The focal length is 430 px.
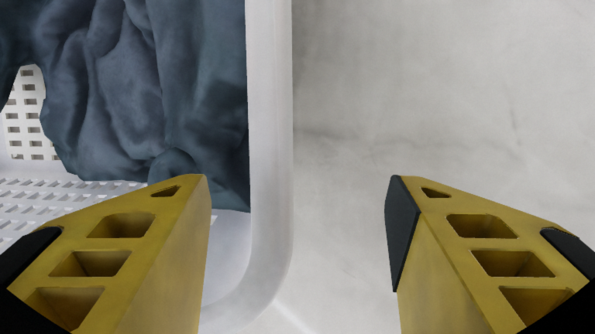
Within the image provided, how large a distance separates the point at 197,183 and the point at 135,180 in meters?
0.142

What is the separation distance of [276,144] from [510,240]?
68 millimetres

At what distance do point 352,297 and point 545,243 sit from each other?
177 millimetres

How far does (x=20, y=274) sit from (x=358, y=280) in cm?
19.3

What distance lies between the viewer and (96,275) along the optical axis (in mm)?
78

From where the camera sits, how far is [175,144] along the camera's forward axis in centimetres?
16.5

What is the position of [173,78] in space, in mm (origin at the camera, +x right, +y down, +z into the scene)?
(-50, -36, 173)

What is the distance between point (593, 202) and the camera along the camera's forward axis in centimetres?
20.1

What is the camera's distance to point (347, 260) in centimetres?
23.7

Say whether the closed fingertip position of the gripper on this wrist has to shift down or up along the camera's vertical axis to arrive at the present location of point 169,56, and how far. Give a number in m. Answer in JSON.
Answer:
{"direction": "up", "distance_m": 0.051}

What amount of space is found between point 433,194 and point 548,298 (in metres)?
0.034

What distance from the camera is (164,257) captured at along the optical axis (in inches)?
2.96

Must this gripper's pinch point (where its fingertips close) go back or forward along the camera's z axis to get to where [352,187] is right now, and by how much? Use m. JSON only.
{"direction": "forward", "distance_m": 0.119}

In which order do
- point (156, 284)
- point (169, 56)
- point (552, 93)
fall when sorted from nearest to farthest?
point (156, 284) < point (169, 56) < point (552, 93)

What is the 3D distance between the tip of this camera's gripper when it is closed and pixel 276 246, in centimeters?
2.7

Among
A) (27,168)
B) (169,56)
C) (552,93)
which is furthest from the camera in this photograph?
(27,168)

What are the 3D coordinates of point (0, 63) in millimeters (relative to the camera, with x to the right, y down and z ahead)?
(-145, -51, 209)

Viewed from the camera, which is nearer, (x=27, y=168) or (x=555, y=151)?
(x=555, y=151)

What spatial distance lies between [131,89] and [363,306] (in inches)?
6.61

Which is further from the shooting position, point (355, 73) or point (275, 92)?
point (355, 73)

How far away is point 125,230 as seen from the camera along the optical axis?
0.089m

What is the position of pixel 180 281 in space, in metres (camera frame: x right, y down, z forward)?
(-0.023, 0.023, 0.085)

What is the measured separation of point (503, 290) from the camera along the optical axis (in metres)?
0.064

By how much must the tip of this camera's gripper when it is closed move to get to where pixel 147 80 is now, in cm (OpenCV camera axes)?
(-6.9, -4.6, 8.7)

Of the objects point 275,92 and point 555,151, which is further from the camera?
point 555,151

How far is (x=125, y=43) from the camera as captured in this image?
0.666 ft

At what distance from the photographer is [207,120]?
0.163m
